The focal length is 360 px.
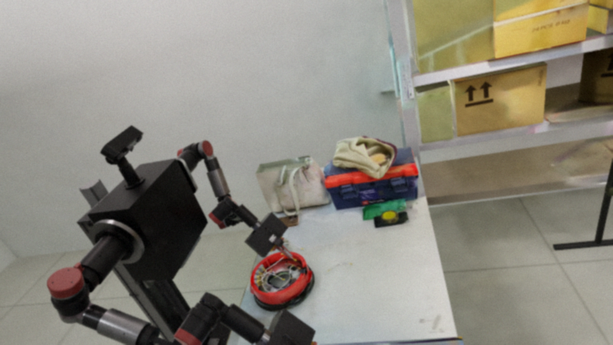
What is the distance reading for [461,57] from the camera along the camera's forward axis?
5.366 feet

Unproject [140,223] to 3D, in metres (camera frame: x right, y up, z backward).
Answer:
(-0.501, -0.153, -1.088)

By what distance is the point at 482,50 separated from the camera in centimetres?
161.0

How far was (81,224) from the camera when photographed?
50.84 inches

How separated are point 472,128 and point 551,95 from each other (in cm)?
51.2

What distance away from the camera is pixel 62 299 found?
0.881m

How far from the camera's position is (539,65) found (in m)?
1.618

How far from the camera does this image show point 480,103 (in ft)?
5.716

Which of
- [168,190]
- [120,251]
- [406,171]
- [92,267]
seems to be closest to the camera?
[92,267]

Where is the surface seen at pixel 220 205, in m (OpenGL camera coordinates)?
(-0.303, -0.117, -1.269)

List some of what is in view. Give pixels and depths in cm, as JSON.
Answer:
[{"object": "green pouch", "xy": [385, 206], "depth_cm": 157.6}, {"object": "beige tote bag", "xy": [279, 177], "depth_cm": 165.3}, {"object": "yellow carton", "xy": [509, 37], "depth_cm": 154.8}]

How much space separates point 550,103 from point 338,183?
1210mm

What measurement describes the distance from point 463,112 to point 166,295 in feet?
5.284

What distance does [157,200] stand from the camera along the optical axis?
46.09 inches

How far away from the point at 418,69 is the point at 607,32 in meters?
0.764

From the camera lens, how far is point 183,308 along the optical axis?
5.324 ft

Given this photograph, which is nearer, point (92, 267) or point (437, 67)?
point (92, 267)

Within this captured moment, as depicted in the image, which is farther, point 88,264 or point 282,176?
point 282,176
